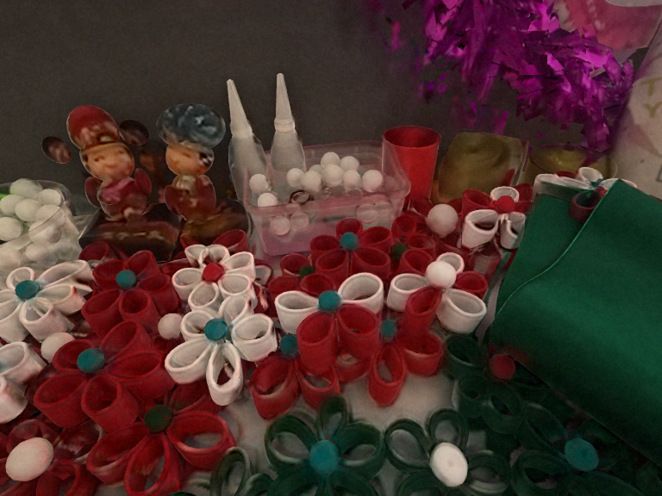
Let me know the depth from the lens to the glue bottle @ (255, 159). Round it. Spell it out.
twenty-five centimetres

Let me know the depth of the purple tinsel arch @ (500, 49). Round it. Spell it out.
twenty-two centimetres

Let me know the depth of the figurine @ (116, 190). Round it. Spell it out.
twenty-three centimetres

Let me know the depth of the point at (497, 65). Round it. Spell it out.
twenty-two centimetres

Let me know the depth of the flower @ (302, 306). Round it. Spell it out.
seventeen centimetres

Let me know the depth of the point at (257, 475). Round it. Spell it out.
thirteen centimetres

